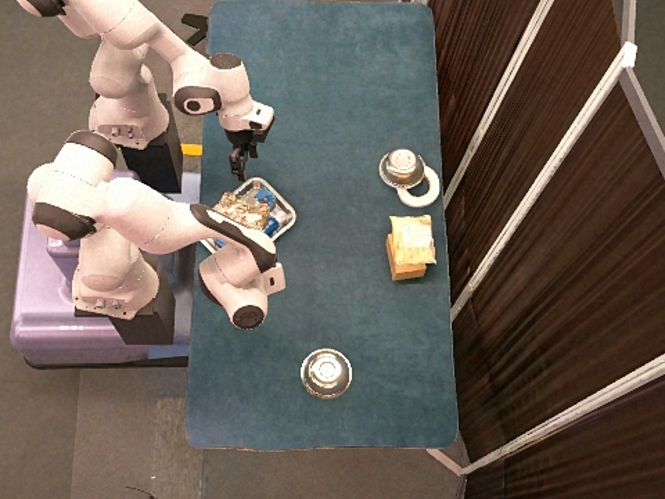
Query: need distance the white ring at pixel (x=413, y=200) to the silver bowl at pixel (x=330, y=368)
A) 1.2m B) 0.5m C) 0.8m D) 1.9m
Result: B)
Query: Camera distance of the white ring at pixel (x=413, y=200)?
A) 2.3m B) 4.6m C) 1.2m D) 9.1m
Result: A)
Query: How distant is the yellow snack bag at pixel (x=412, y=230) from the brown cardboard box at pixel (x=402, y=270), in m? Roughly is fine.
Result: 0.1m
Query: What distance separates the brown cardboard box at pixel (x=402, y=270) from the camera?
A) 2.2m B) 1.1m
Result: A)
